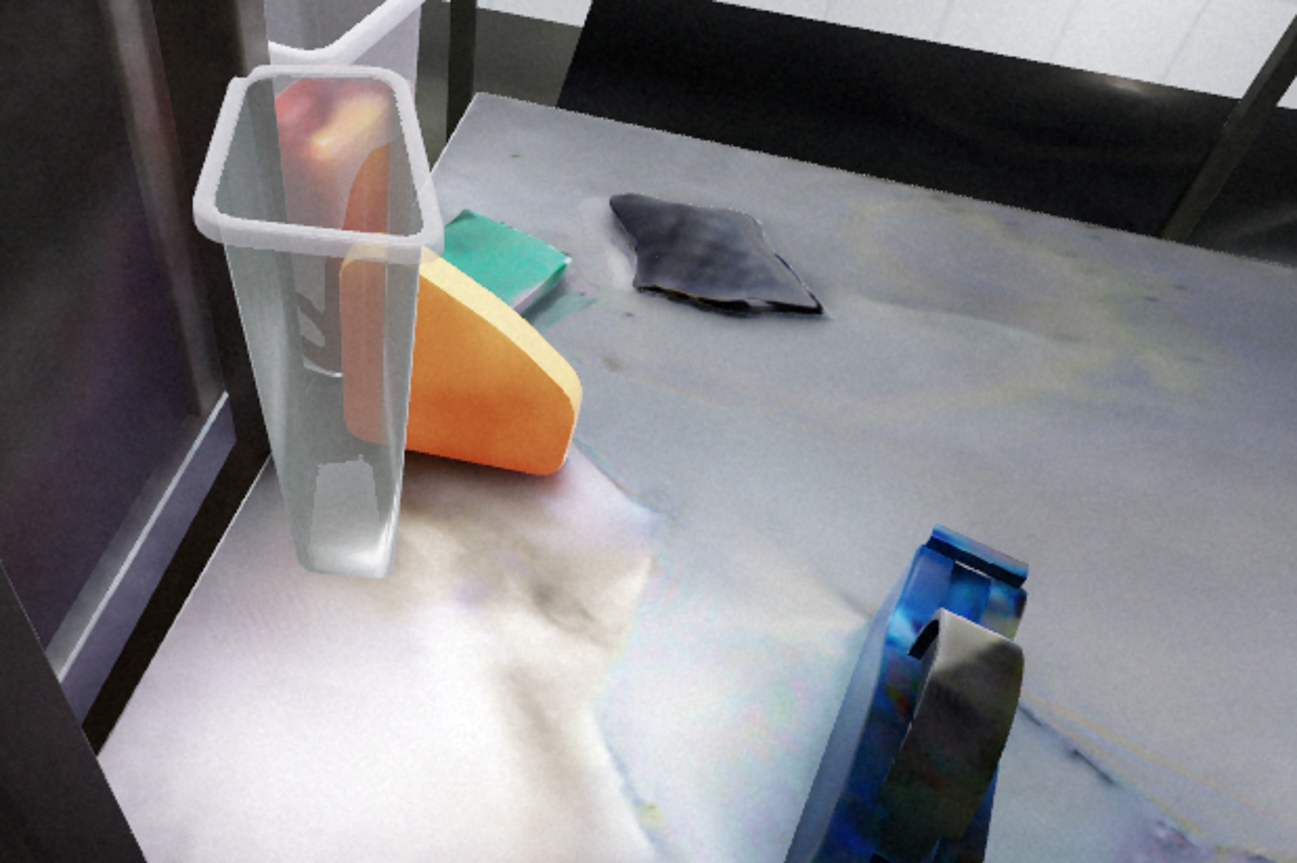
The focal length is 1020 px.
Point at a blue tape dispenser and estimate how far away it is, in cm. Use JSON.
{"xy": [941, 715], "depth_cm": 37.9}
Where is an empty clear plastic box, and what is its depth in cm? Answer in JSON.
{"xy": [315, 252], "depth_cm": 36.5}
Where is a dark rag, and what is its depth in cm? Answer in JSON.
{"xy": [707, 269], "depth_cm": 75.4}
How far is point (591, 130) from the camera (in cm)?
89.2
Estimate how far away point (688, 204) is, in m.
0.812
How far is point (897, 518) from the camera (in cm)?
62.3
